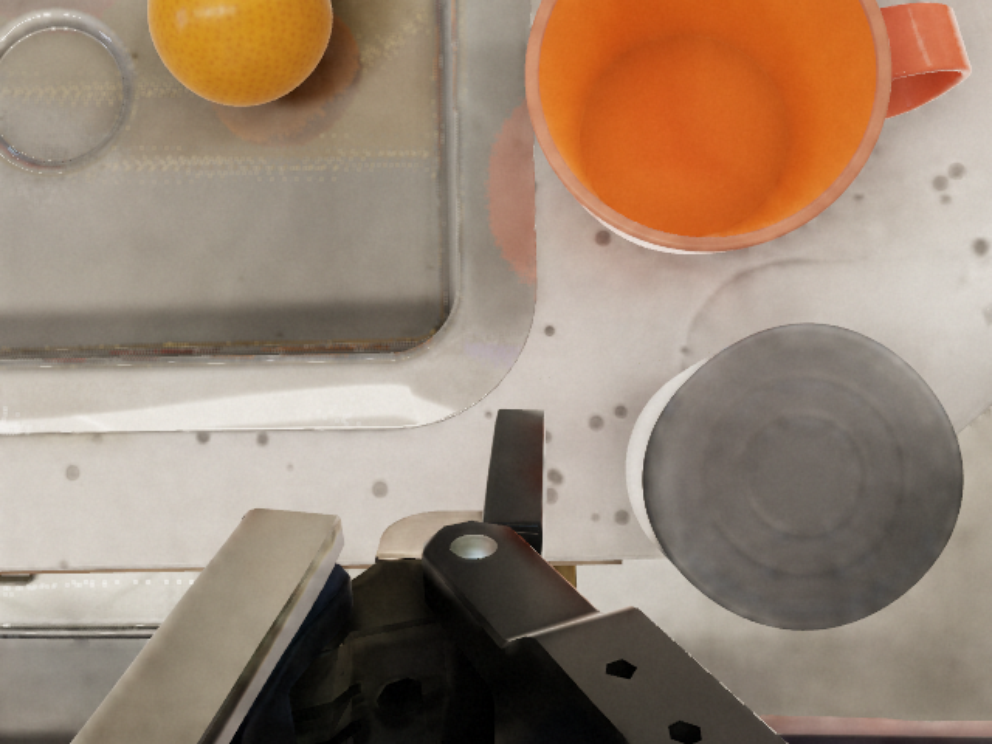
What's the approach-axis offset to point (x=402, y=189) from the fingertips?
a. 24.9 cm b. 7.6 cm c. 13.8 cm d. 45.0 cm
c. 13.8 cm
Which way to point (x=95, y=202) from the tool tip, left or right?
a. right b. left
b. left
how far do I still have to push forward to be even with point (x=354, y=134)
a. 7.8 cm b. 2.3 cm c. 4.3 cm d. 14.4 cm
d. 14.4 cm
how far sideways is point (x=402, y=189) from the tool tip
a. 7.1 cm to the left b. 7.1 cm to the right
a. 7.1 cm to the left
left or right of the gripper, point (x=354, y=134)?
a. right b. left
b. left
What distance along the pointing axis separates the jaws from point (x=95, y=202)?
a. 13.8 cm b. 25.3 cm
a. 13.8 cm
